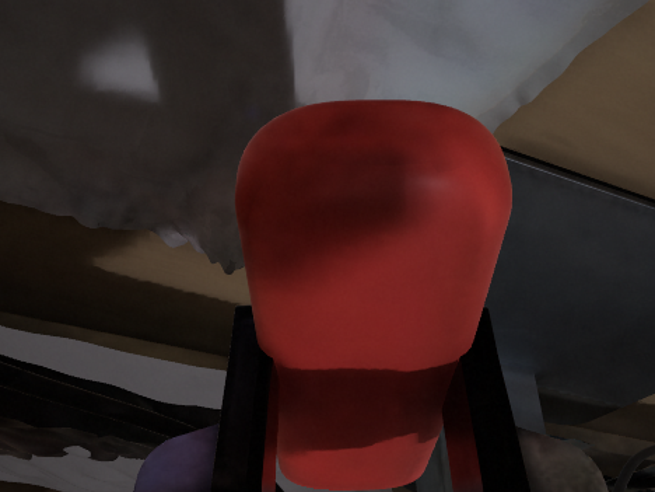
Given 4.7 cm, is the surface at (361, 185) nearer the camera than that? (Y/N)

N

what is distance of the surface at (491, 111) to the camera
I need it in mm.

189 mm

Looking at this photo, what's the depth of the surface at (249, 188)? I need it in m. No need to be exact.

0.08 m

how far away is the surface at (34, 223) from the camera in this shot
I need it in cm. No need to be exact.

25 cm

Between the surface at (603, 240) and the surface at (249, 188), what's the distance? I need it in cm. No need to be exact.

21 cm

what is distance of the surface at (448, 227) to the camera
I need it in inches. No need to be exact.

3 in

